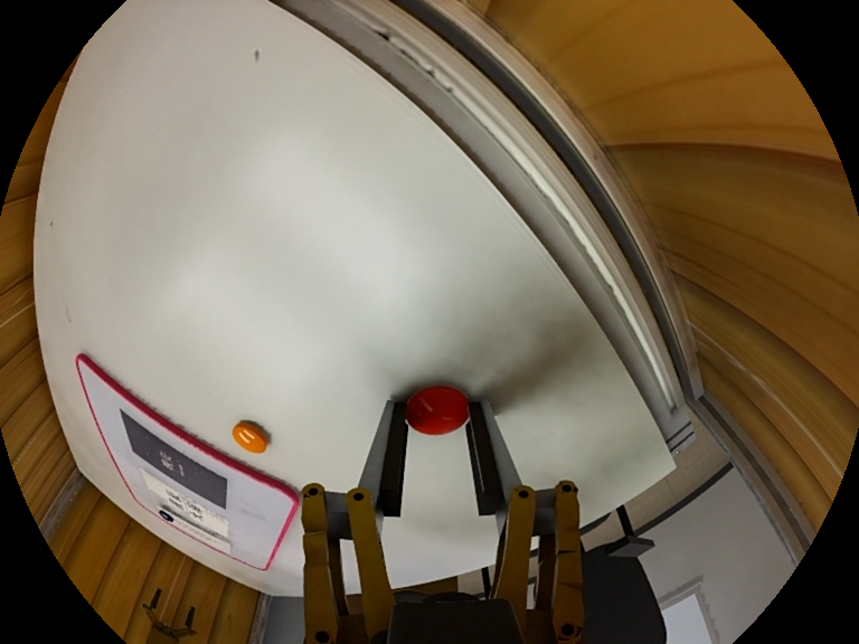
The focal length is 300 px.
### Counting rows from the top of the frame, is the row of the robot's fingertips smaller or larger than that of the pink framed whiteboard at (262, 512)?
Smaller

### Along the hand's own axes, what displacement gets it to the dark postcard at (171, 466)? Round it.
Left by 29 centimeters, then down by 11 centimeters, then forward by 1 centimeter

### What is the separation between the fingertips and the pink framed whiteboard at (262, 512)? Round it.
25 centimeters

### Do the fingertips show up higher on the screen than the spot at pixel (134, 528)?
Yes

